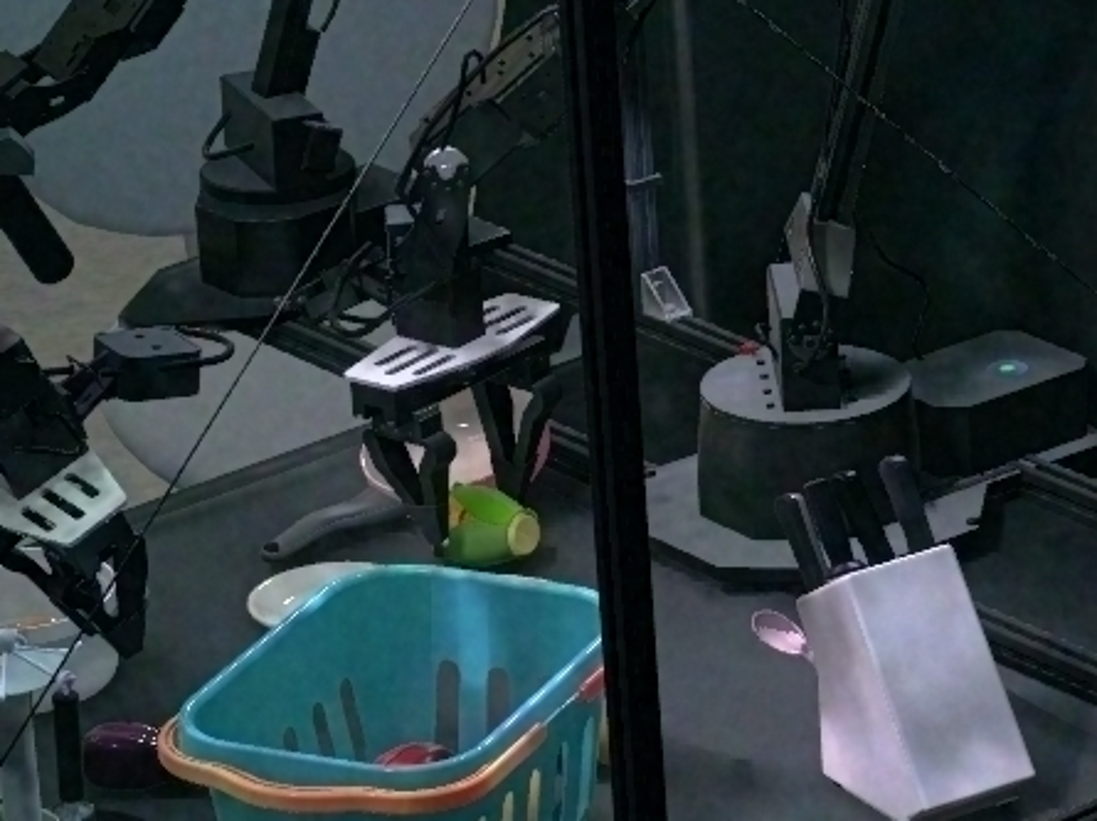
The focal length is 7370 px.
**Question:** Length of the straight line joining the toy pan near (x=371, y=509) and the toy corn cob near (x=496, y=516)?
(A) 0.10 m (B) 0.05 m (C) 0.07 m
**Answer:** (A) 0.10 m

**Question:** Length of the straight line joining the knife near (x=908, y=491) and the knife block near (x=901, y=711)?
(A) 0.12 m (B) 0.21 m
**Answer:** (A) 0.12 m

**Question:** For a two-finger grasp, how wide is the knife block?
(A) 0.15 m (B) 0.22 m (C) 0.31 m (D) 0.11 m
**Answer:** (D) 0.11 m

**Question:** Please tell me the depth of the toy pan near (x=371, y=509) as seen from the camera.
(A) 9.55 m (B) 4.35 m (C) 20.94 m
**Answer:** (B) 4.35 m

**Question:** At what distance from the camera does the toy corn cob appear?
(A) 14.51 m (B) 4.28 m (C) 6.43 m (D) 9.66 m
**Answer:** (B) 4.28 m

